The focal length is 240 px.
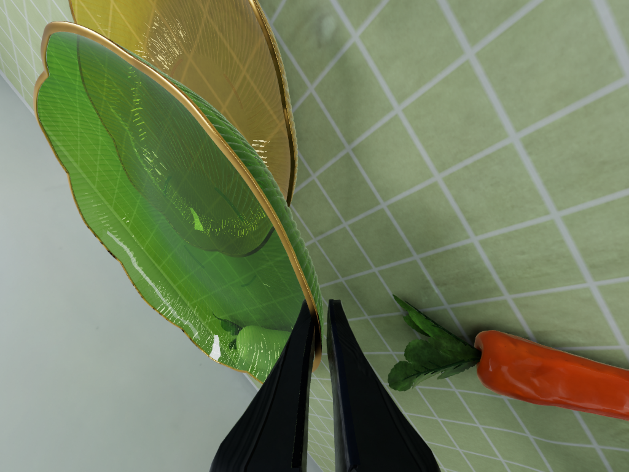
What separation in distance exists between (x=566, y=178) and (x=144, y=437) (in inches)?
24.40

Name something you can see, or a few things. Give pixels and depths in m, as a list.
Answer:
- green plate (206, 241): 0.193 m
- orange carrot (499, 354): 0.151 m

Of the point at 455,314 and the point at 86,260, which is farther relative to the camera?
the point at 86,260

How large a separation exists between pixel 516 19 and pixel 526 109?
38mm

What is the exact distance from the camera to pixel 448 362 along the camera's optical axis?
0.167 meters

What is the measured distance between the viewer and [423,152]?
145 mm

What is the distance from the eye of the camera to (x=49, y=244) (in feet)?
1.334

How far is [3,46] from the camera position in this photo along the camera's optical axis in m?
0.371

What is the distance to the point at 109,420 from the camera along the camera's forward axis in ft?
1.244

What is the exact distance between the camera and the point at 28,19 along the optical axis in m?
0.302

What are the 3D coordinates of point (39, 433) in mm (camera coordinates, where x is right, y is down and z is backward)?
(-387, 278, -333)

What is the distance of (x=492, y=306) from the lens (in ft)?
0.553

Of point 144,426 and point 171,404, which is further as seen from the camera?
point 171,404

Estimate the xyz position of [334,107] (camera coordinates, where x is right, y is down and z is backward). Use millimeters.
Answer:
(14, -87, -161)

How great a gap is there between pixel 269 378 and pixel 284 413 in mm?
13

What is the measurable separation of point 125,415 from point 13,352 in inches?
7.29

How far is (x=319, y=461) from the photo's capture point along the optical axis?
1.737 ft

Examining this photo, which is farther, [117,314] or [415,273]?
[117,314]
